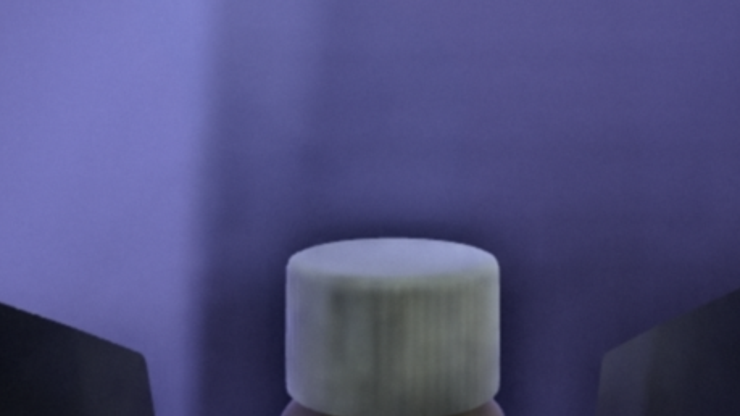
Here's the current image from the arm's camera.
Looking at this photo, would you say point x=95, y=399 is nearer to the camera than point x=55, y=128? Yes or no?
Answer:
yes
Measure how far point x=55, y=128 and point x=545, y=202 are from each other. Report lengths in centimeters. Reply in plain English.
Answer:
Around 5.5 cm, point to point.
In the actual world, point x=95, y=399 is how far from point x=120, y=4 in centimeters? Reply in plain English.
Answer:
About 4.7 cm.
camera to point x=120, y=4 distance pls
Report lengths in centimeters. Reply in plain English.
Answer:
10.0 cm or so.
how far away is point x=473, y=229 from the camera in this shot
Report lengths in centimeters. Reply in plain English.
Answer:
Approximately 10.3 cm.
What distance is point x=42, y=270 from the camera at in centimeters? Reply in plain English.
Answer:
It's roughly 10.5 cm from the lens.
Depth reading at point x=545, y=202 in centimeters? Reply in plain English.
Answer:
About 10.3 cm from the camera.
